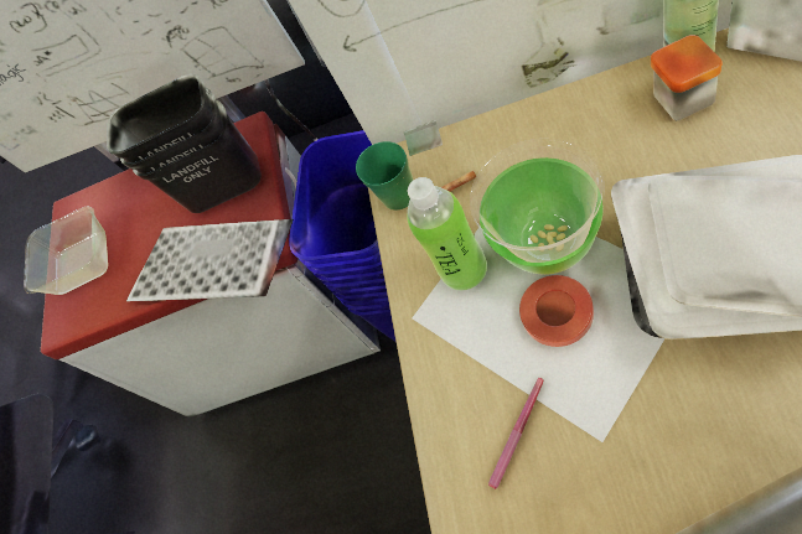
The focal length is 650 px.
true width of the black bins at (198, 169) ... 197 mm
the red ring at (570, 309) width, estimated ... 90 mm
